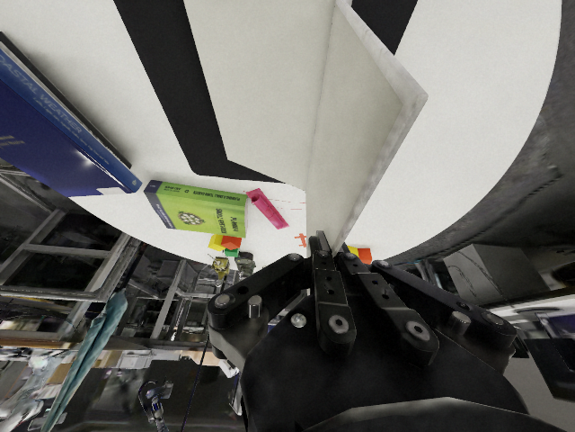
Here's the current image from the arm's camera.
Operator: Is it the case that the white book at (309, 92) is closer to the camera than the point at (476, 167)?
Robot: Yep
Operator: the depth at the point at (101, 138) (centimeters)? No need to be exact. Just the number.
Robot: 39
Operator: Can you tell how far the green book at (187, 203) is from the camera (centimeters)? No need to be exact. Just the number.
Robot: 50
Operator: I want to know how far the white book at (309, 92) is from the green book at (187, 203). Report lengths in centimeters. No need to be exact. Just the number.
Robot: 43
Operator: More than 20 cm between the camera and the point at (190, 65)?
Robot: Yep
